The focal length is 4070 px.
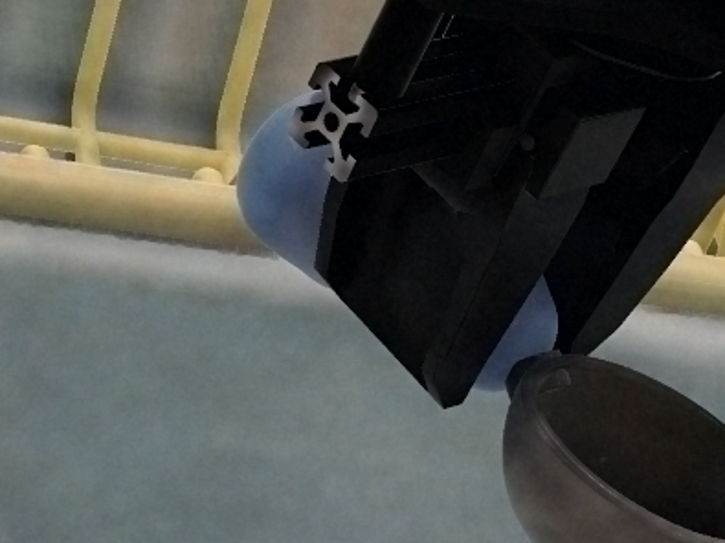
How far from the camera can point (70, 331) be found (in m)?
0.571

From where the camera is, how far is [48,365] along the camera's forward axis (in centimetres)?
57.3

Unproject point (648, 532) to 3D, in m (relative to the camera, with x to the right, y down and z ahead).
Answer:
(0.034, 0.031, 0.487)

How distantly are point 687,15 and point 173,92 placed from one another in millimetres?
254

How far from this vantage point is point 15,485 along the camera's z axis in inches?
22.88

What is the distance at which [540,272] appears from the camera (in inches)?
19.52

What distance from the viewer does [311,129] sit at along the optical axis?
46.2 centimetres

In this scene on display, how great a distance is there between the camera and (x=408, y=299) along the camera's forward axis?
50.6 cm

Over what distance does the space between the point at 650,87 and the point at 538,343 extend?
3.6cm

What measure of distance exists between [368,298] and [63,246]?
7.1cm

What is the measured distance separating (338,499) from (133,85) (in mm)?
138

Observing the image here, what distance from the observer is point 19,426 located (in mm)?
577

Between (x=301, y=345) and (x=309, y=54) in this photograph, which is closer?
(x=301, y=345)

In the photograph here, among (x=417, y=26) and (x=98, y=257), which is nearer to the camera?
(x=417, y=26)

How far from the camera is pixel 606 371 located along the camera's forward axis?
51.6 centimetres

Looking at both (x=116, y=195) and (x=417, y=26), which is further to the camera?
(x=116, y=195)

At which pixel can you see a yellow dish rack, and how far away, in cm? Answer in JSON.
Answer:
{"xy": [98, 193], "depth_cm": 56.9}

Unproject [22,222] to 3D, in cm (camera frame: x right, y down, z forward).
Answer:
(-4.7, -0.7, 56.8)

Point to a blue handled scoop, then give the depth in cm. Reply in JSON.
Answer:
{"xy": [641, 496], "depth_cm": 51.9}
